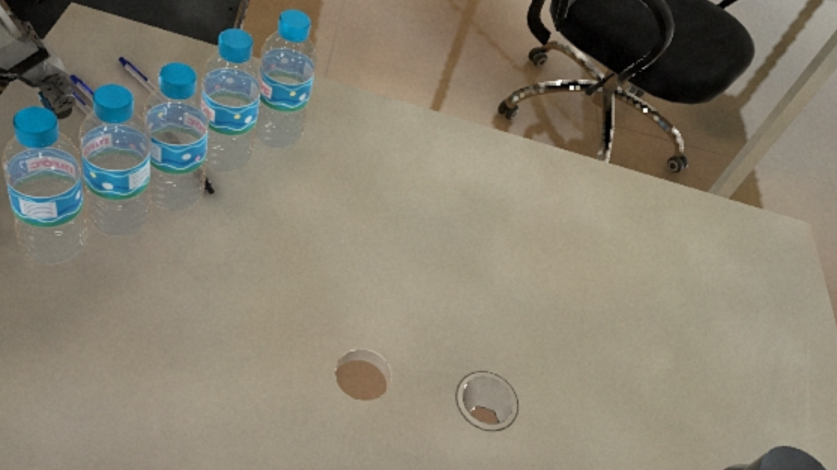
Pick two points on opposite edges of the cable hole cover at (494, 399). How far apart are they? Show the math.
True size ~ 5.0 cm
Opposite edges: (464, 389), (512, 405)
Apparent size = sqrt((512 - 464)**2 + (405 - 389)**2) = 51 px
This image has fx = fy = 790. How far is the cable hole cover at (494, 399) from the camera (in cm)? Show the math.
Depth = focal length * true size / apparent size = 790 * 5.0 / 51 = 77.5 cm
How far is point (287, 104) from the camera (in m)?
0.84
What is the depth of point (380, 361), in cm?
77.3
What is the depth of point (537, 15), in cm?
202.3
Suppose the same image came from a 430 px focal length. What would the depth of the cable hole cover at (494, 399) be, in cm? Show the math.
Depth = focal length * true size / apparent size = 430 * 5.0 / 51 = 42.2 cm
